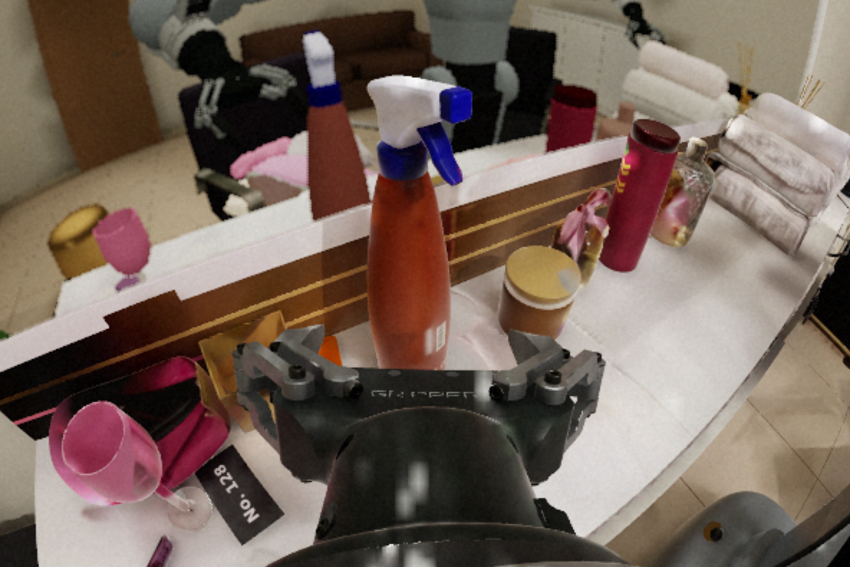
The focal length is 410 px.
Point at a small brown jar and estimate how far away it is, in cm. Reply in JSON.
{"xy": [550, 322], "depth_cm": 38.2}
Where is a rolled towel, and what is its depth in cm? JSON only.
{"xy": [751, 155], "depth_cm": 54.3}
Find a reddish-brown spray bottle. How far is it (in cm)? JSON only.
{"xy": [422, 260], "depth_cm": 27.0}
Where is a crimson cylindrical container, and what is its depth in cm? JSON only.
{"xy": [642, 177], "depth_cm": 40.0}
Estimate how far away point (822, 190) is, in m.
0.435
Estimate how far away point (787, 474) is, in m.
0.961
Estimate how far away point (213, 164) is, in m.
0.266
